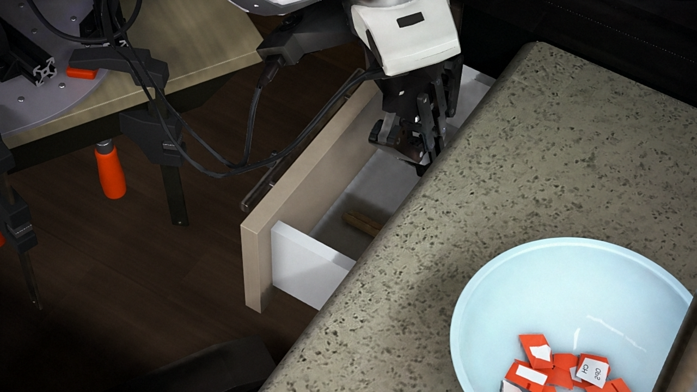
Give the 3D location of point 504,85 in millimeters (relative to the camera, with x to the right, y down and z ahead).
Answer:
(141, -100, 1106)

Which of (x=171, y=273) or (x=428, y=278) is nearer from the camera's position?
(x=428, y=278)

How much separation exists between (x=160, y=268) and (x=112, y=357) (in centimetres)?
18.1

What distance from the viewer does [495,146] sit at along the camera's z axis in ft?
3.48

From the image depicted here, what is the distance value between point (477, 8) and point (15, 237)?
0.49m

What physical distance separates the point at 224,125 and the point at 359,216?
108.8cm

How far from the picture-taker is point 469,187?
1031 millimetres

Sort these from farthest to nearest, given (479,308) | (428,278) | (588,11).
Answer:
(588,11) > (428,278) > (479,308)

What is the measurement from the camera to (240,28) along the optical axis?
3.974ft

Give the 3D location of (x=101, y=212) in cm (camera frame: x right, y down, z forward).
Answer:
(-42.1, 2.8, 208.5)

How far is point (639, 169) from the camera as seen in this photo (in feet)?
3.44

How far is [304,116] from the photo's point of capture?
2230mm

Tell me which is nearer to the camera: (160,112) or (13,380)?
(160,112)

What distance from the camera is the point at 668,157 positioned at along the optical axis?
1056 mm

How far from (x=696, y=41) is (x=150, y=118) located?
51.7cm

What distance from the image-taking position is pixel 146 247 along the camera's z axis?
80.37 inches

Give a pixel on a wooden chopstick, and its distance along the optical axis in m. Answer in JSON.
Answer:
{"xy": [362, 226], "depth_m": 1.156}

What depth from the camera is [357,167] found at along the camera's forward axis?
1.19 meters
